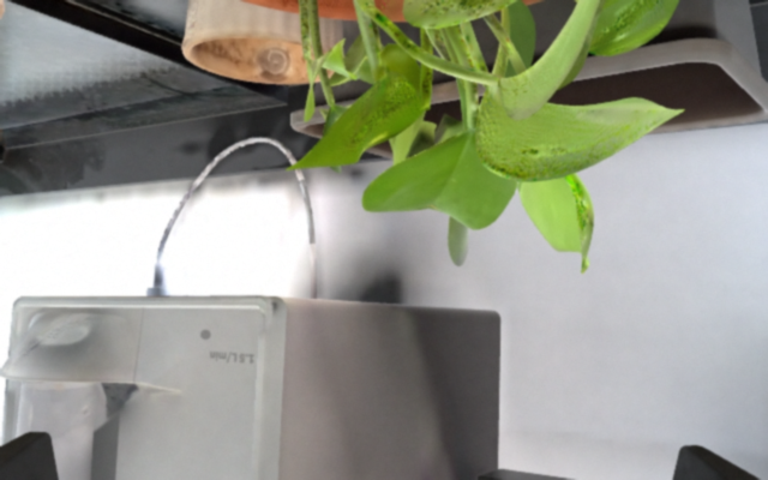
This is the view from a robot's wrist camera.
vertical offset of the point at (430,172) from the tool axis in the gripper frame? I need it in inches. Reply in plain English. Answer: The up/down move of the end effector in its own frame that lines it up with the point at (430,172) is 0.5 in down.
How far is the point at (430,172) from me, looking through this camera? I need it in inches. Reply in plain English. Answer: The point at (430,172) appears at a camera distance of 10.4 in.
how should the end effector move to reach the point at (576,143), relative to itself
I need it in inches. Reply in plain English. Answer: Reaching the point at (576,143) means the fingers travel 2.3 in right, 0.4 in up and 4.8 in forward.
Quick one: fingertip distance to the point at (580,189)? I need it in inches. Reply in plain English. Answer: The gap between the jaw tips and the point at (580,189) is about 5.6 in.
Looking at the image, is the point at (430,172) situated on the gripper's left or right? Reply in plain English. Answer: The side of the gripper that the point at (430,172) is on is the right.
